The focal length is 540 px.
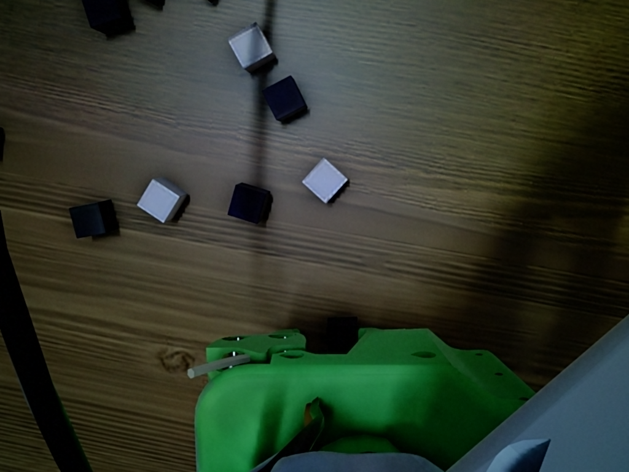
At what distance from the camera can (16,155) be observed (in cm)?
19.3

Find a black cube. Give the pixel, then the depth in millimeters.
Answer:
(101, 217), 185 millimeters

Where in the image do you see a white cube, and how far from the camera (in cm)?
[255,42], 17.2 cm

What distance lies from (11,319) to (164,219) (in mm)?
120

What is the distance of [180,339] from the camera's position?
0.662ft

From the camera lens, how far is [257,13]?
7.10 inches

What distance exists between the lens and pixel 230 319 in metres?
0.199

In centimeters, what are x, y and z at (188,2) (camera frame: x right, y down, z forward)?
(-4.2, -7.8, 18.1)

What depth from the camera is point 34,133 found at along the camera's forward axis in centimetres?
19.2

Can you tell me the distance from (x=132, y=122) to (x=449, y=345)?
13.8 cm

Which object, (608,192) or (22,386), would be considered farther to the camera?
(608,192)

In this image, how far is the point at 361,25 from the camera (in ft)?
0.587

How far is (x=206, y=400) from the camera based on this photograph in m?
0.093

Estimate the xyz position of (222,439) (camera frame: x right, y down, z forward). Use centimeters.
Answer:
(-1.6, 3.6, 9.4)

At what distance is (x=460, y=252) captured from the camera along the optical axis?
190 mm

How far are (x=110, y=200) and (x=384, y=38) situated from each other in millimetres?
111

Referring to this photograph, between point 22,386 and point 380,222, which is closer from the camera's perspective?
point 22,386

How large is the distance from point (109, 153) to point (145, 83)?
0.028m

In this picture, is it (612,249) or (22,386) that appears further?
(612,249)
